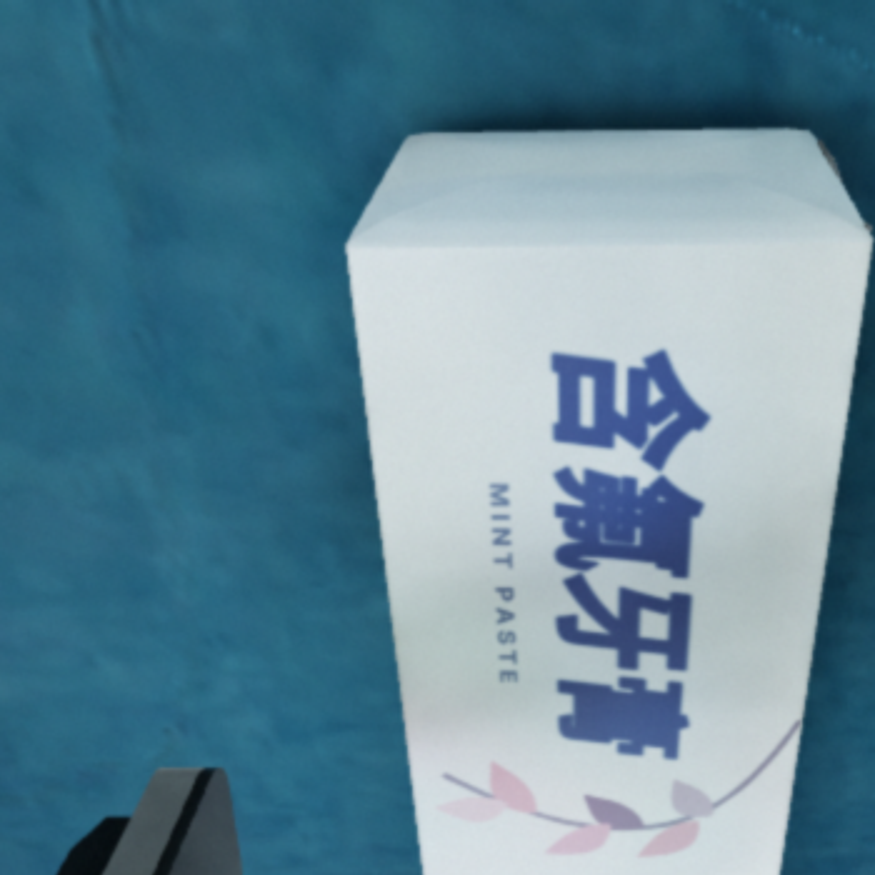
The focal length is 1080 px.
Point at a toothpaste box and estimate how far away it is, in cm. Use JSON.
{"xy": [508, 306], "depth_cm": 11.6}
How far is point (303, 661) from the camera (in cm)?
19.8
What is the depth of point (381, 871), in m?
0.229
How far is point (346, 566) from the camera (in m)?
0.186
